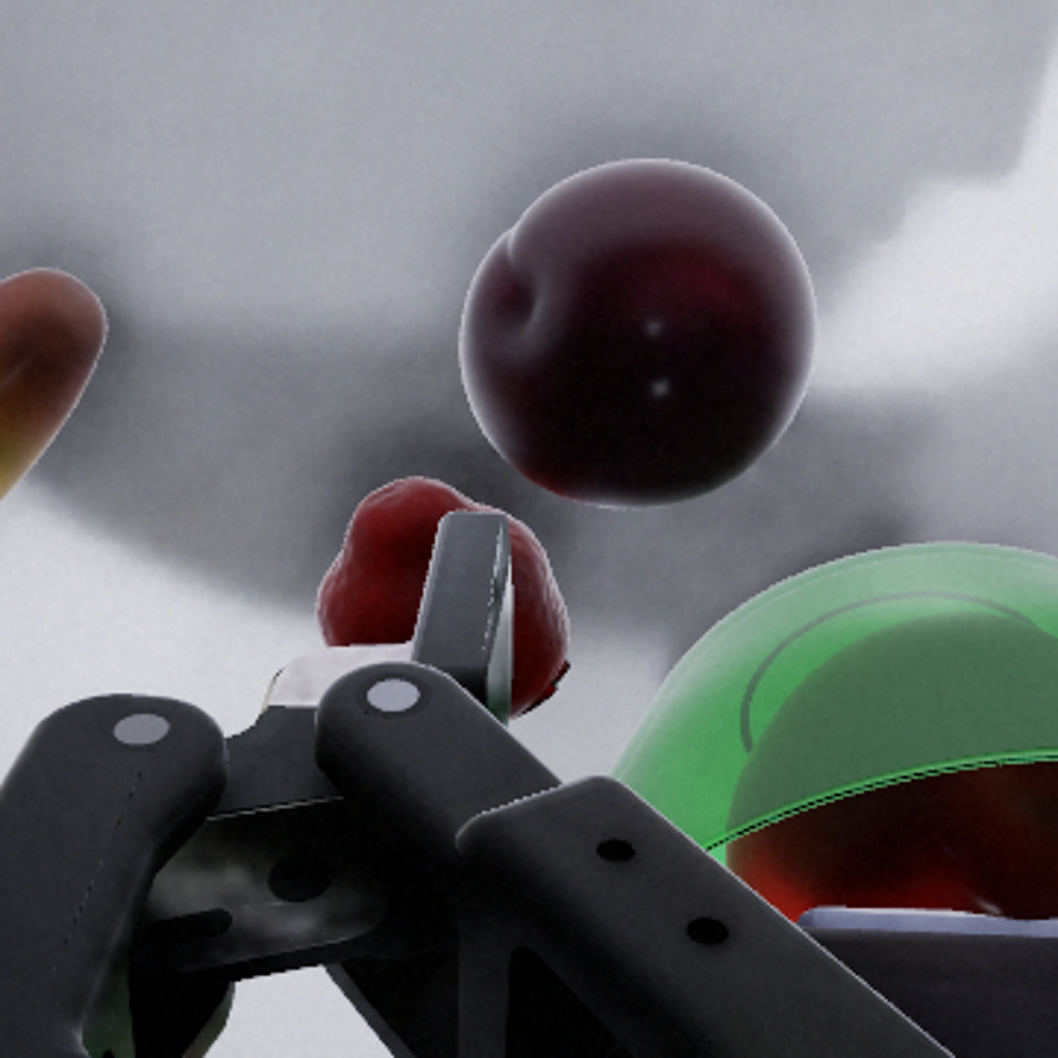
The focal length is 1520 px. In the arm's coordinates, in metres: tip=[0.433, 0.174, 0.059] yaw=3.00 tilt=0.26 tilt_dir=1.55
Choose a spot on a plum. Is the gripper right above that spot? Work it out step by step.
Plum: at (703, 348)
Going straight down, the gripper lands at: (788, 334)
Error right in the image ≈ -0.012 m
Error up in the image ≈ 0.002 m
Image right, in the arm's axes = (cos(yaw), sin(yaw)) = (cos(3.00), sin(3.00)) = (-0.990, 0.141)
Image up, in the arm's axes = (-sin(yaw), cos(yaw)) = (-0.141, -0.990)
Move = error right · image right + error up · image up = -0.012 · (-0.990, 0.141) + 0.002 · (-0.141, -0.990) = (0.012, -0.004) m
Target = tip + move = (0.433, 0.174) + (0.012, -0.004) = (0.445, 0.170) m
Length of the move = √(0.012² + (-0.004)²) = 0.013 m
Lined up (within 0.02 m)? 0.013 < 0.02, so yes
